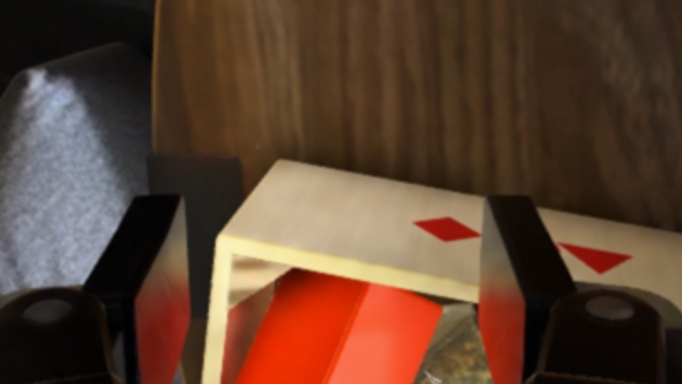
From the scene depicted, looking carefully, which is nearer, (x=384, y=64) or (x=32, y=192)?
(x=384, y=64)

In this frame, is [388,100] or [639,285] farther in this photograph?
[388,100]

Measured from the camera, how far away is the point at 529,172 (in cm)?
28.0

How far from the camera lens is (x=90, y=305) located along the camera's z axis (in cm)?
10.9

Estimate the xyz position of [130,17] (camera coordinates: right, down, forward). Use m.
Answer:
(-0.285, -0.236, 1.380)

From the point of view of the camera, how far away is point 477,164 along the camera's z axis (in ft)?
0.925

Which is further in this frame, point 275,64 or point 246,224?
point 275,64

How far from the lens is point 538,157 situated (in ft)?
0.914

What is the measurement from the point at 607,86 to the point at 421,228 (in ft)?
0.211

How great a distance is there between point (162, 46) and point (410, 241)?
3.74 inches

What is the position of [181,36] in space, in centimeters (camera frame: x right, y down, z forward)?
(-4.5, -4.3, 28.5)

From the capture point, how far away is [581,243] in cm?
25.9

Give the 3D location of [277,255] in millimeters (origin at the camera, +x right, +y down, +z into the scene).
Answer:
(-14, 14, 231)

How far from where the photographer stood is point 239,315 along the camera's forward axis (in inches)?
9.99

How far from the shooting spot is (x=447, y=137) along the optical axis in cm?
28.1

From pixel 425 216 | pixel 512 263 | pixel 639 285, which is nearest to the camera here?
pixel 512 263

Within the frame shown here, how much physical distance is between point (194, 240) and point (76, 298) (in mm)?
191

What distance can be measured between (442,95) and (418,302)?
0.063 metres

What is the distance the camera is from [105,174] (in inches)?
40.26

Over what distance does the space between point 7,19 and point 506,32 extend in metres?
1.261

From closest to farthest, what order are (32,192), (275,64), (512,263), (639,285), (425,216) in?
(512,263) → (639,285) → (425,216) → (275,64) → (32,192)

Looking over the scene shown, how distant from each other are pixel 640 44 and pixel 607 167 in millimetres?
34

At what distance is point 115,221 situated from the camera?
1.025 meters
